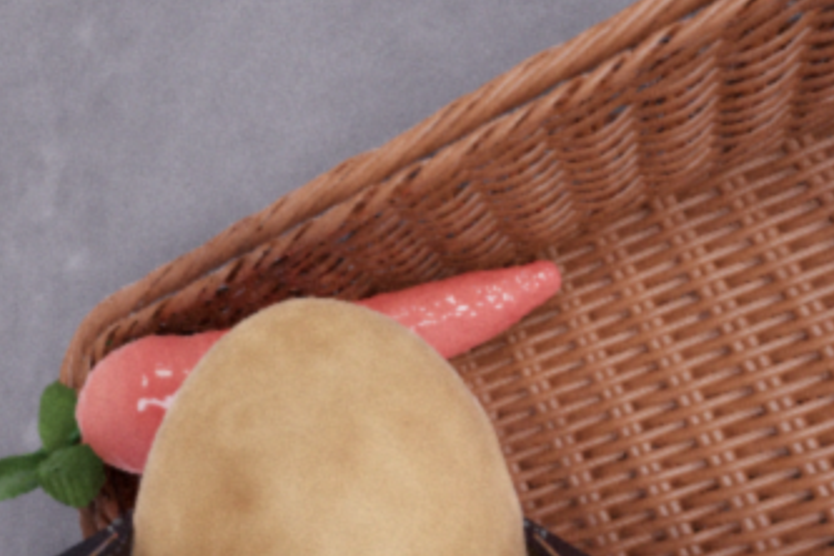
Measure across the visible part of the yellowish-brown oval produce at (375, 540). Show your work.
Physical size ≈ 6.2 cm
Opposite edges: (135, 540), (525, 540)
Apparent size = 525 - 135 = 390 px
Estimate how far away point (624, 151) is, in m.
0.183
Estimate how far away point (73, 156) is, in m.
0.336
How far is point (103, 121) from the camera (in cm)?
33.0
